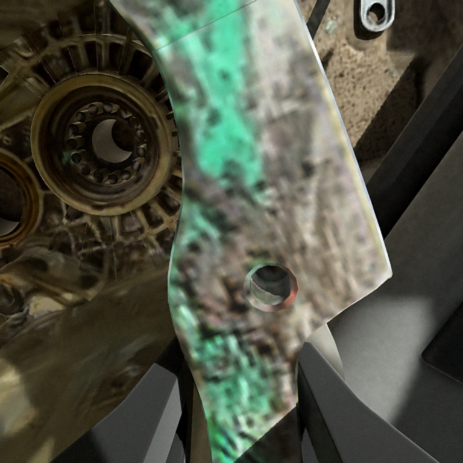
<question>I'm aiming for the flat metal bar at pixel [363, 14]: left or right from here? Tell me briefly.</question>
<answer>Looks like right.</answer>
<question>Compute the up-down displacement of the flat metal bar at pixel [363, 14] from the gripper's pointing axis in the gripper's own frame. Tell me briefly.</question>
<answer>Looks like 2.5 cm up.</answer>
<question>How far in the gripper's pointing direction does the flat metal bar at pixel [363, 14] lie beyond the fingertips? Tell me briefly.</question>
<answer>Looks like 39.3 cm.</answer>
